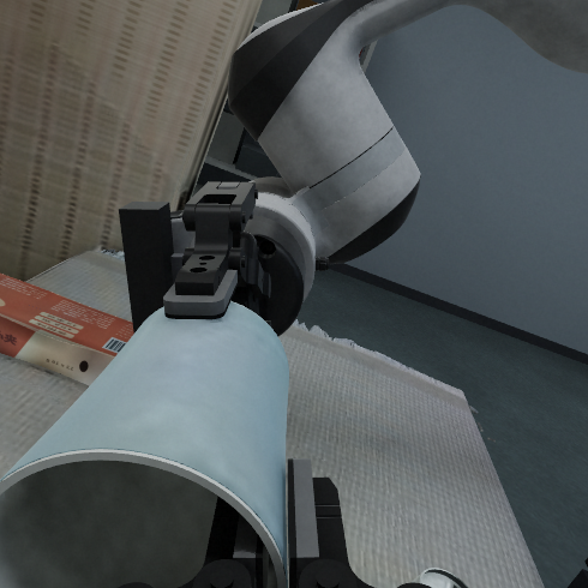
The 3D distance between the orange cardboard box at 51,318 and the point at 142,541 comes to 46.6cm.
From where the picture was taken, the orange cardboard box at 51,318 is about 57.4cm away.
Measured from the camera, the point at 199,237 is 21.5cm away.
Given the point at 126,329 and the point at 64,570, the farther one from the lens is the point at 126,329.
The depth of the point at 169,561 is 16.4cm.
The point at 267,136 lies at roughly 38.5cm from the camera.
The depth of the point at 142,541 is 16.9cm.
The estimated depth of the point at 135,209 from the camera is 31.4cm.
